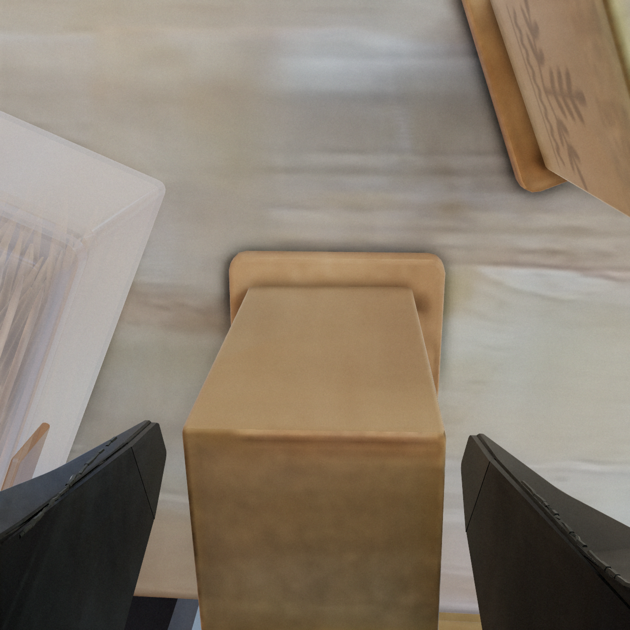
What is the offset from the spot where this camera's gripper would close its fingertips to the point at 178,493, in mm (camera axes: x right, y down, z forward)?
(-40, 33, 79)

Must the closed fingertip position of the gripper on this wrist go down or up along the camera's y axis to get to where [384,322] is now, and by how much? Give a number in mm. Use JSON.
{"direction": "up", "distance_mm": 19}

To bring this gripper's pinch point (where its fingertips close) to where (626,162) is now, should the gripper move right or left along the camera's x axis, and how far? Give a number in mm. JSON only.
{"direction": "right", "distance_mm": 48}

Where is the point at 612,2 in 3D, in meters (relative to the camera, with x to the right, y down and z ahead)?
(0.039, -0.041, 0.097)

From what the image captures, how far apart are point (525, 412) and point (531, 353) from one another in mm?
18

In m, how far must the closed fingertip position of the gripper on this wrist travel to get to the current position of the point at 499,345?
0.079

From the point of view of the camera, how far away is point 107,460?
0.118m

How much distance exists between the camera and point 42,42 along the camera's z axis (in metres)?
0.183

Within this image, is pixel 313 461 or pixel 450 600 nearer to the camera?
pixel 313 461

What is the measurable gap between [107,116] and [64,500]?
11.7 cm

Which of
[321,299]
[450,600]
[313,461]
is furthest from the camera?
[450,600]

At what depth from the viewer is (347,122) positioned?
0.186 metres

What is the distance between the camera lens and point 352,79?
0.182 m

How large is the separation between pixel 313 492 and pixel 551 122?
0.295 ft

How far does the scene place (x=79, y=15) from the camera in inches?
7.11

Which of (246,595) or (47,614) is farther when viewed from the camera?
(246,595)

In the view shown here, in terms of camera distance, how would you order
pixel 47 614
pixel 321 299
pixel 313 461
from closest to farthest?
pixel 47 614
pixel 313 461
pixel 321 299

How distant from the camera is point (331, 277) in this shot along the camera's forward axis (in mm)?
191

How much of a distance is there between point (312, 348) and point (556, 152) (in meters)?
0.067

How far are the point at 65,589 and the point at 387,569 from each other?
0.172ft

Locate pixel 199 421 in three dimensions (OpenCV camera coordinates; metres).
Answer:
(-0.019, 0.017, 0.120)

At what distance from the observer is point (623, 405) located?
0.207 meters

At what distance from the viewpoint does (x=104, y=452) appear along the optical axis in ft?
0.396

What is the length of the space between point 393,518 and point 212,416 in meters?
0.034

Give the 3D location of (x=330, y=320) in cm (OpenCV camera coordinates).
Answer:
(0.4, 0.1, 16.6)

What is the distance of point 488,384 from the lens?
8.14 inches

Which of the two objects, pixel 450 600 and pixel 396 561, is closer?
pixel 396 561
